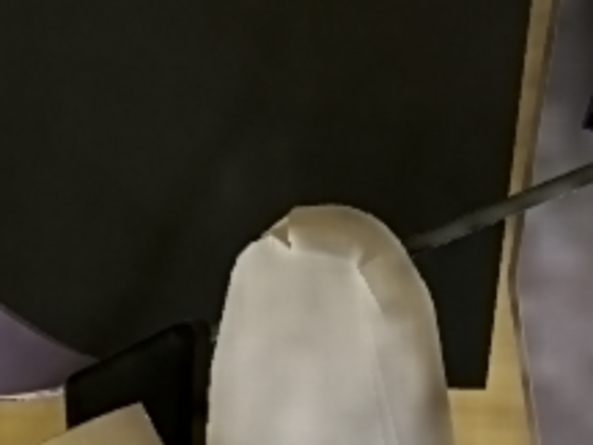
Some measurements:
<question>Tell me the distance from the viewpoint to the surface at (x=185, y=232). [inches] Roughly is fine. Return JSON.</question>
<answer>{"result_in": 10}</answer>
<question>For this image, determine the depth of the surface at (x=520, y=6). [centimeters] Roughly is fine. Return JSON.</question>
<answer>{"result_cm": 26}</answer>
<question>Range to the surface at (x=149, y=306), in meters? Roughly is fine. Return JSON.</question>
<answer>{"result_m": 0.27}</answer>
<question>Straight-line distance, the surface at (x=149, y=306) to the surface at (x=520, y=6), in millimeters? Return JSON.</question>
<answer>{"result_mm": 224}</answer>
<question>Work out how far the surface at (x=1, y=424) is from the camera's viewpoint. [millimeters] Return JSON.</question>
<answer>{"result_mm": 270}</answer>
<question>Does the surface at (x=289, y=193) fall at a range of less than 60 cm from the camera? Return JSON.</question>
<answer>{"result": true}</answer>
